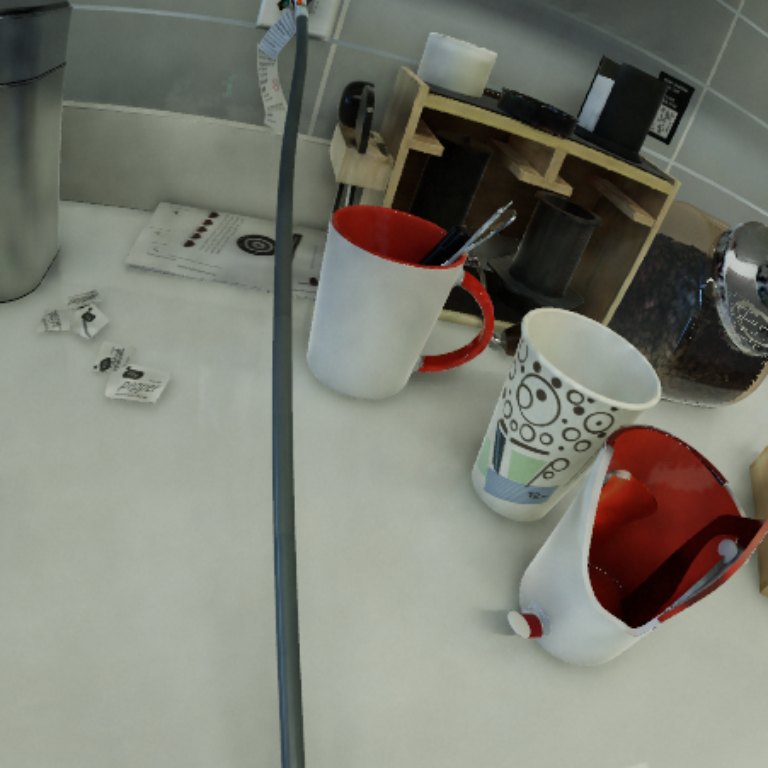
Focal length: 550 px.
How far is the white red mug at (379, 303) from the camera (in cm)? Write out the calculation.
Real size ≈ 12.0 cm
Edge pixels: (316, 293), (493, 323)
Apparent size = √((493 - 316)² + (323 - 293)²) = 180 px
Depth = focal length · real size / apparent size = 550 · 12.0 / 180 = 36.7 cm
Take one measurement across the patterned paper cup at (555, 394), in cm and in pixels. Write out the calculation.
Real size ≈ 13.0 cm
Edge pixels: (471, 478), (616, 334)
Apparent size = √((616 - 471)² + (478 - 334)²) = 204 px
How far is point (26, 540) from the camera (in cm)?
22.6
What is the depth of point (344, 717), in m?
0.217
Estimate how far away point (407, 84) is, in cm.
40.3
